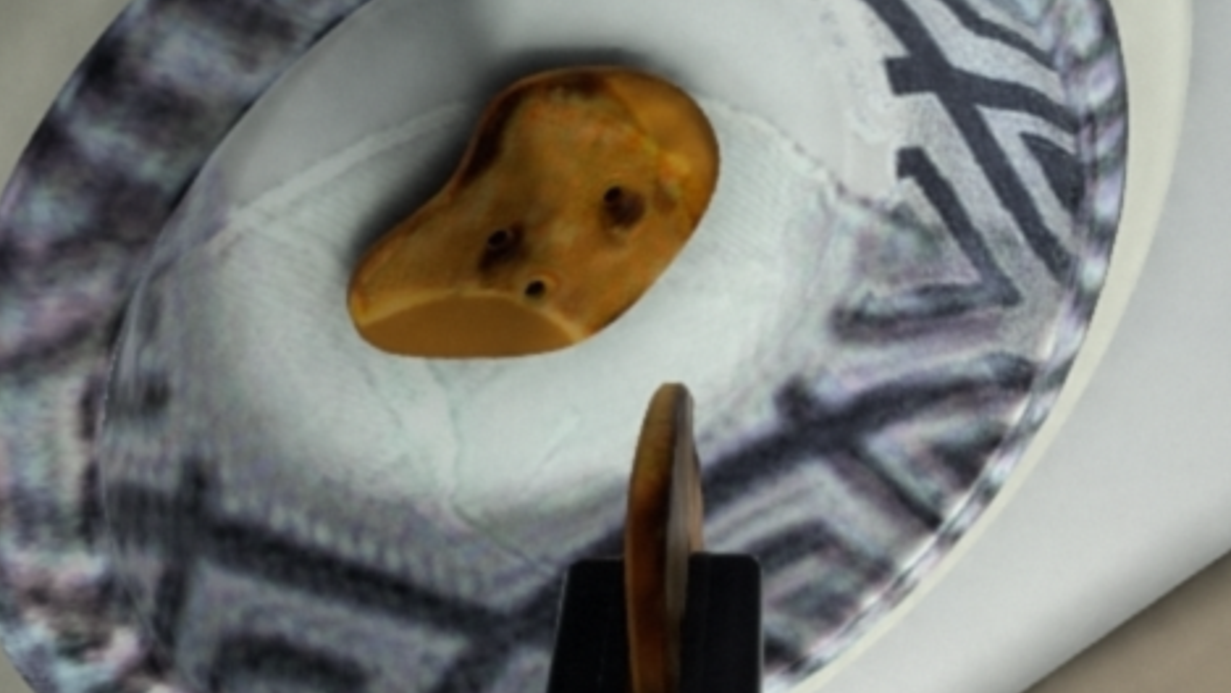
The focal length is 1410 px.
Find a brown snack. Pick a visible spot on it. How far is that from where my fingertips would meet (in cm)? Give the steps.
Where the fingertips would meet: at (666, 619), depth ~ 13.2 cm
Brown snack: at (607, 132), depth ~ 18.6 cm
Ahead = object depth - fingertip depth = 18.6 - 13.2 = 5.4 cm
Right of the fingertips ~ -1.2 cm
Down from the fingertips ~ -4.8 cm
Total distance = sqrt(ahead**2 + right**2 + down**2) = sqrt(5.4**2 + (-1.2)**2 + (-4.8)**2) = 7.3 cm
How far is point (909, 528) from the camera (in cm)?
21.9
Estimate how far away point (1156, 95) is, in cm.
23.1
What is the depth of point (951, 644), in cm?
30.8
